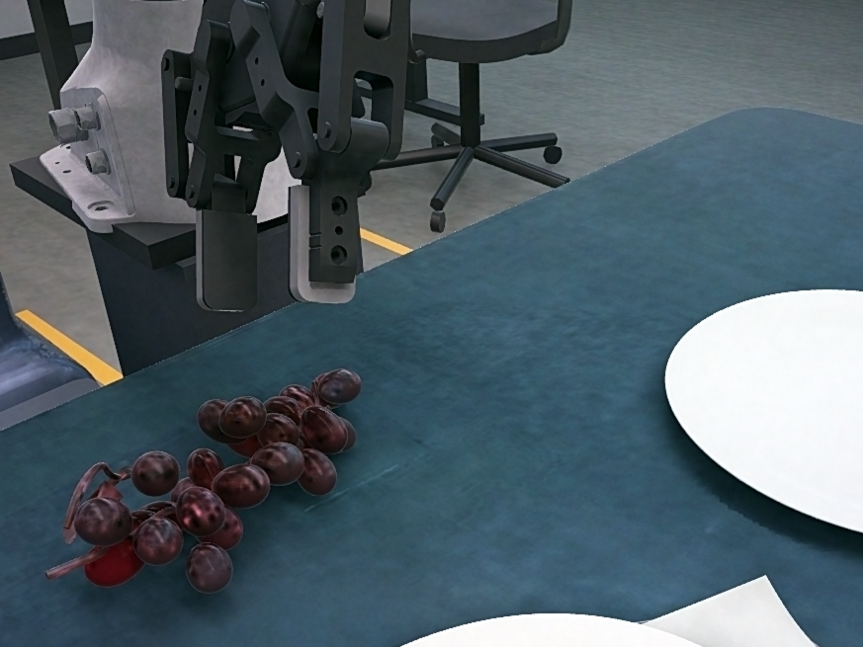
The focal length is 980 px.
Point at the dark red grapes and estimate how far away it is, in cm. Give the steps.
Position in the image: (122, 560)
Opposite edges: (84, 569), (347, 420)
Apparent size = sqrt((347 - 84)**2 + (569 - 420)**2) = 302 px
Actual size ~ 11.9 cm
Distance = focal length * actual size / apparent size = 980 * 11.9 / 302 = 38.6 cm
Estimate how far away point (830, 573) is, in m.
0.388
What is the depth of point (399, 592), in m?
0.379
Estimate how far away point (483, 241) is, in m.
0.646
